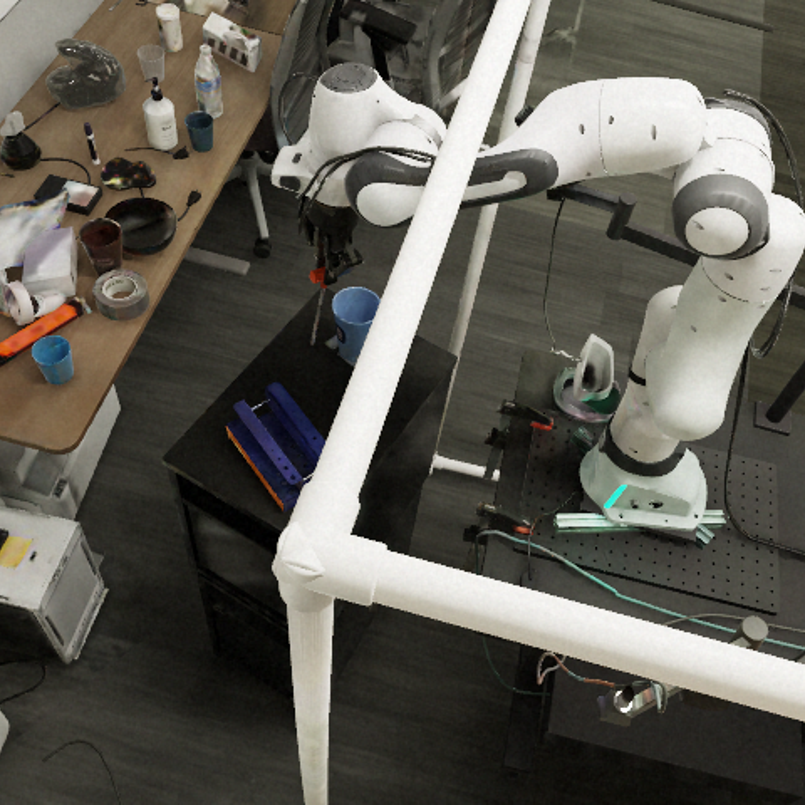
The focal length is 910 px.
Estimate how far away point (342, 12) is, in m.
2.91
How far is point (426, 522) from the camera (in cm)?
266.9
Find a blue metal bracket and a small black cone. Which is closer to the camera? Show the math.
Blue metal bracket: at (290, 458), depth ≈ 161.7 cm
Small black cone: at (14, 158), depth ≈ 226.7 cm
Comparison: 161.7 < 226.7
Closer to the camera: blue metal bracket
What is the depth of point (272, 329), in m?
3.02
